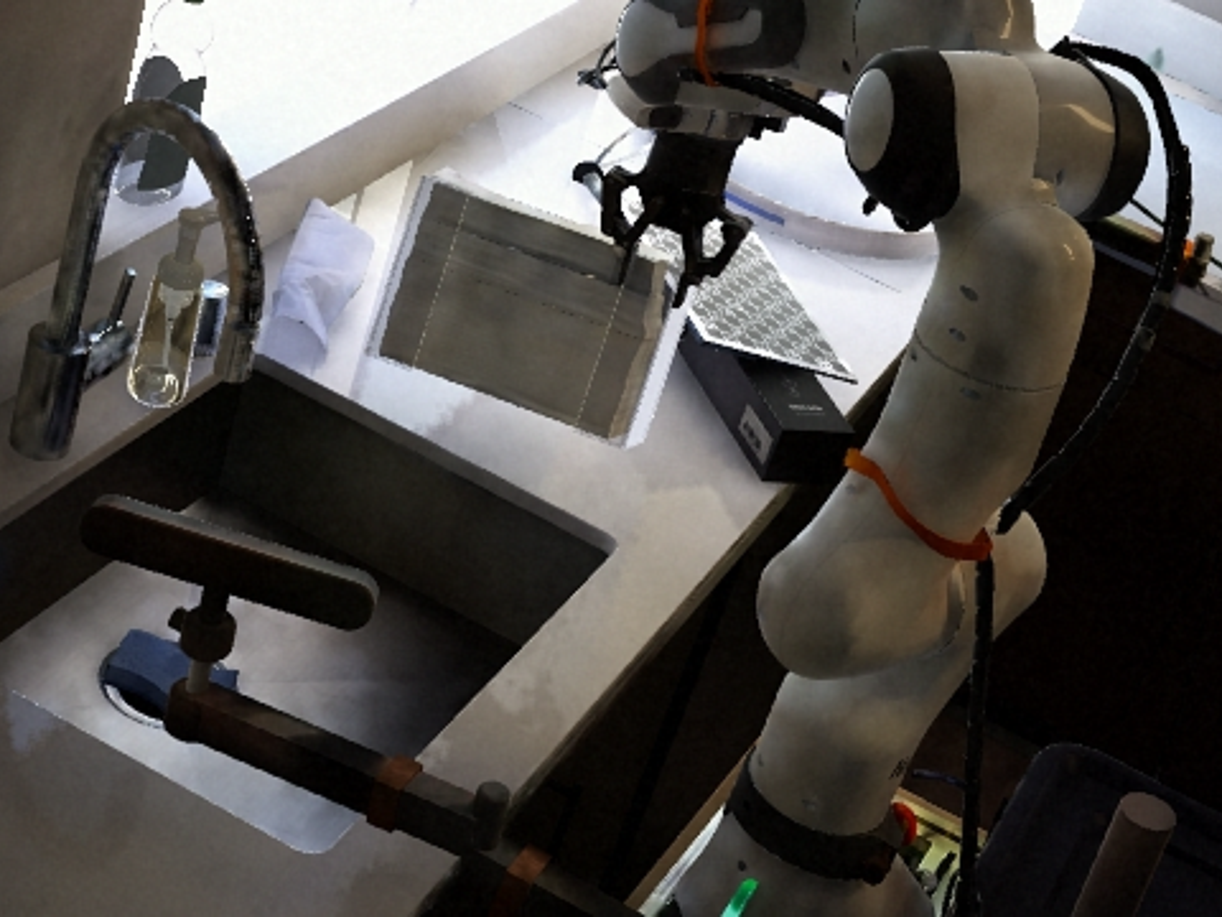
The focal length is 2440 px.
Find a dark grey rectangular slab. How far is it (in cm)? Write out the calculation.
Pixel: (482, 255)
Opposite edges: (452, 249), (615, 307)
Apparent span = √((615 − 452)² + (307 − 249)²) = 173 px
Actual span ≈ 16.2 cm
Depth = focal length × actual span / apparent span = 2440 × 16.2 / 173 = 228.5 cm
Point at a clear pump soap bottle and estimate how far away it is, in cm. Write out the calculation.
Pixel: (166, 322)
Opposite edges: (151, 404), (177, 290)
Apparent span = √((177 − 151)² + (404 − 290)²) = 117 px
Actual span ≈ 11.1 cm
Depth = focal length × actual span / apparent span = 2440 × 11.1 / 117 = 231.5 cm
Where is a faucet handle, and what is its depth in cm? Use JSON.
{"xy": [108, 332], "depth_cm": 213.7}
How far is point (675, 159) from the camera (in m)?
2.119
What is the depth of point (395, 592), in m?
2.385
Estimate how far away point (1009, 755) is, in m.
3.710
